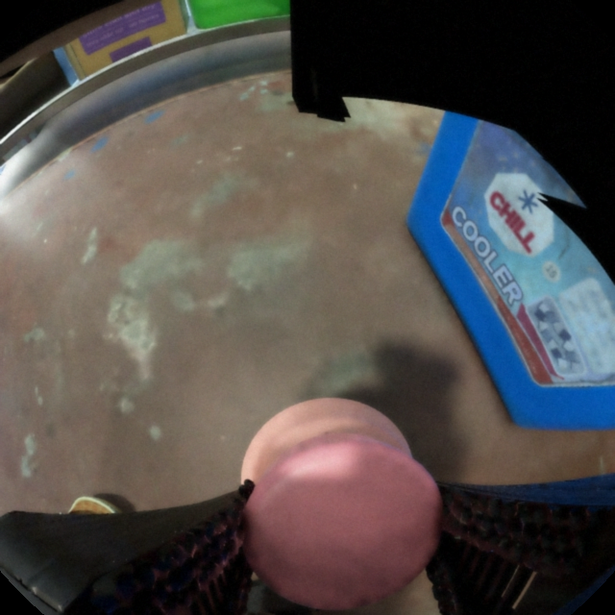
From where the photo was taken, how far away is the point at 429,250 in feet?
1.14

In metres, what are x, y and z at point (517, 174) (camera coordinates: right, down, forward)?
(0.174, -0.110, 0.167)

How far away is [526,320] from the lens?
217mm

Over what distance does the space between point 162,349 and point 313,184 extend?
1.131ft

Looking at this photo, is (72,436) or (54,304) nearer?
(72,436)

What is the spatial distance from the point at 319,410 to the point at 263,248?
1.047ft

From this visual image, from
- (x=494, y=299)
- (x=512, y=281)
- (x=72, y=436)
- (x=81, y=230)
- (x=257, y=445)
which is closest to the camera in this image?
(x=257, y=445)

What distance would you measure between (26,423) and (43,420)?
0.207 ft

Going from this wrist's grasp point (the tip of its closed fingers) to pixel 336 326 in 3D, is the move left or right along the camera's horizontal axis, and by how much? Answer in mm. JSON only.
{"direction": "right", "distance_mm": 27}

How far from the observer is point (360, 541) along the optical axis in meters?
0.05

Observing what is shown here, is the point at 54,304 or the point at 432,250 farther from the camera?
the point at 54,304

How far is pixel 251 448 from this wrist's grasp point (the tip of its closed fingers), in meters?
0.04

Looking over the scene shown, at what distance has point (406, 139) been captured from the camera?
48.4 cm

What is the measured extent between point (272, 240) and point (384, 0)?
38.6cm

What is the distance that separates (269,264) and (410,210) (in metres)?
0.21

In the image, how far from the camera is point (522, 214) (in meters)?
0.18

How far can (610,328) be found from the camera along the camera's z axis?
0.12 m

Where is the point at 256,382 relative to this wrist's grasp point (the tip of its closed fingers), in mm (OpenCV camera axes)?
(-72, 26, 247)

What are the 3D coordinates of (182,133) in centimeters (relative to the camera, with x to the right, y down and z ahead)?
(-28.6, -39.8, 50.6)

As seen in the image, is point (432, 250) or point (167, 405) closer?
point (167, 405)

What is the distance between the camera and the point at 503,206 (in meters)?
0.20

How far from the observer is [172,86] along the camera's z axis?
624 millimetres

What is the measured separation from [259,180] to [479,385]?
0.47 meters

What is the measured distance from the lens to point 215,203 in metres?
0.42

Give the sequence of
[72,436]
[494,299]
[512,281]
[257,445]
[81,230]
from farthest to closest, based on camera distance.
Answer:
1. [81,230]
2. [72,436]
3. [494,299]
4. [512,281]
5. [257,445]

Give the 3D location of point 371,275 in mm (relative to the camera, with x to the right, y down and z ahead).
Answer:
(87, -44, 372)

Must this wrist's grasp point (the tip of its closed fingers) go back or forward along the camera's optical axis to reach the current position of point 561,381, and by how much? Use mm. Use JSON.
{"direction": "forward", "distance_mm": 108}
